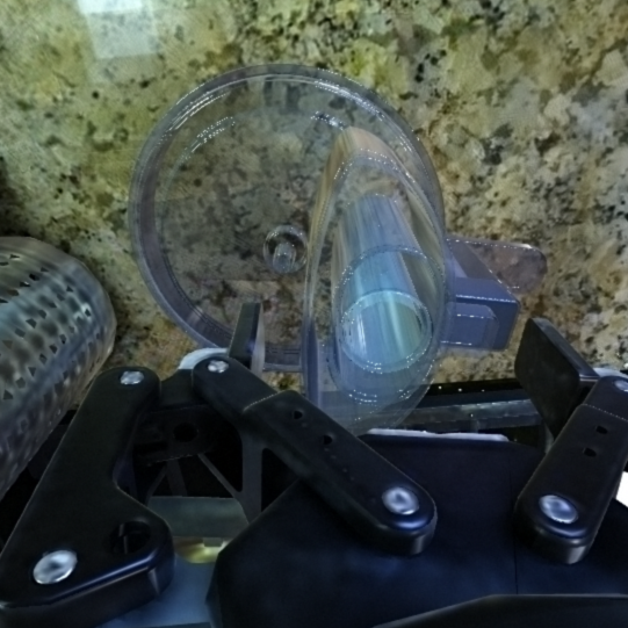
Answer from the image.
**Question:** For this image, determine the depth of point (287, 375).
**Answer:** Around 40 centimeters.

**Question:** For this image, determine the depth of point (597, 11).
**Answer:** Around 28 centimeters.

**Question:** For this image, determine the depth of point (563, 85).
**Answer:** Around 30 centimeters.

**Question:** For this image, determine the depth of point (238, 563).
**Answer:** Around 7 centimeters.

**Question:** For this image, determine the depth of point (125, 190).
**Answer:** Around 33 centimeters.

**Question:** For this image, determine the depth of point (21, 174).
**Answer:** Around 33 centimeters.

